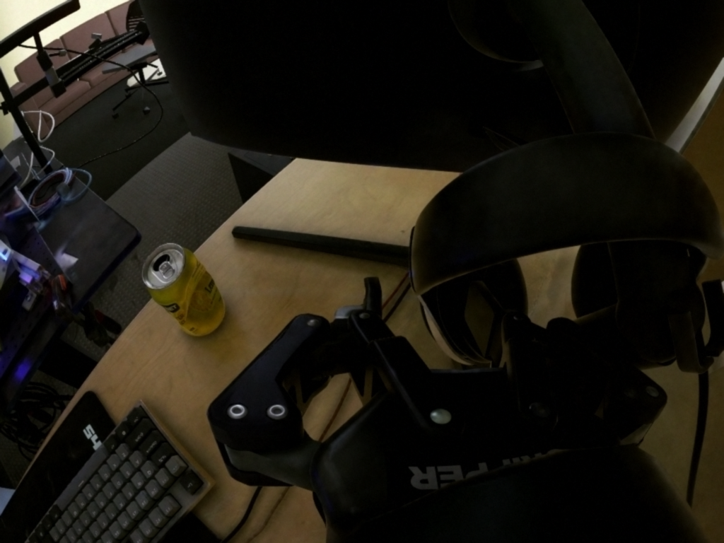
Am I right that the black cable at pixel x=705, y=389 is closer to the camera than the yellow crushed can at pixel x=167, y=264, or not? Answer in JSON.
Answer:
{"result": true}
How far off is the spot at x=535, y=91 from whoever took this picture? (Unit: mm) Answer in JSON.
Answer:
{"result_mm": 242}
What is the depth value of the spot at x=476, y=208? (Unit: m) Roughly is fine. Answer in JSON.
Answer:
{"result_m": 0.12}
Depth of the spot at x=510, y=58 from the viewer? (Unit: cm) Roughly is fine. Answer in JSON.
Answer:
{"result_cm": 20}
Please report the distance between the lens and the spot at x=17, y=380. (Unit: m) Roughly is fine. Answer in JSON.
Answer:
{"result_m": 0.33}
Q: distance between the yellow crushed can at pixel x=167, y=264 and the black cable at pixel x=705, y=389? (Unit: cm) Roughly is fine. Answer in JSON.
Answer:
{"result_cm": 42}
